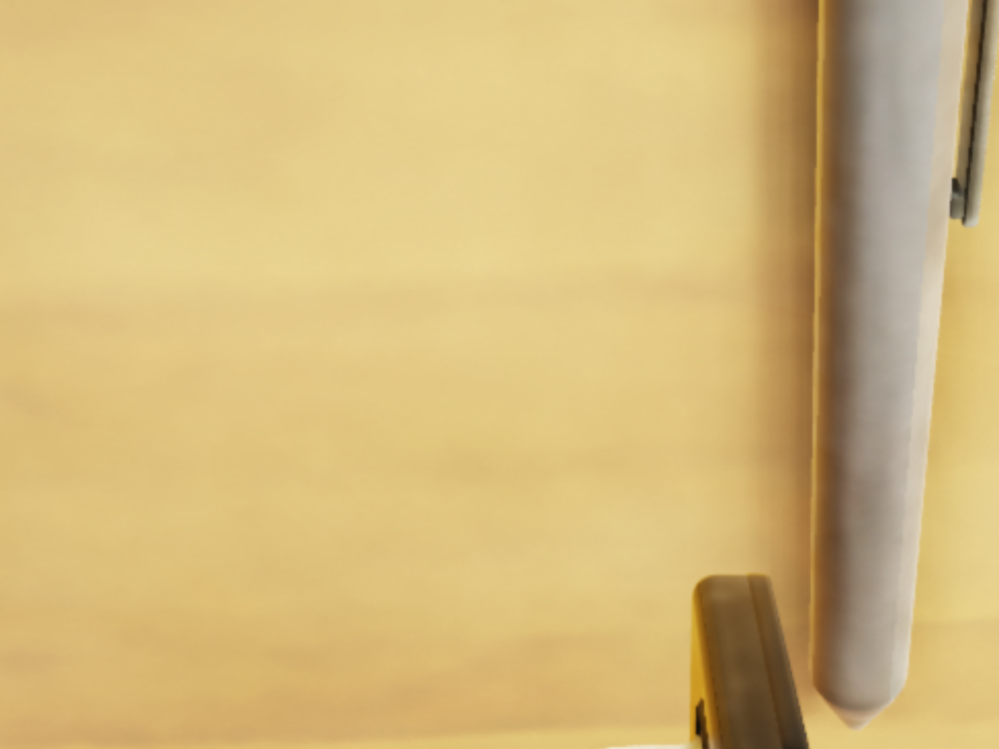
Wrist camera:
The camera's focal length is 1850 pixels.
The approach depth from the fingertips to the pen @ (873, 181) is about 1.2cm.
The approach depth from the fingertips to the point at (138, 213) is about 3.0cm.
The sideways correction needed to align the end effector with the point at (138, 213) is 7.3cm to the left.
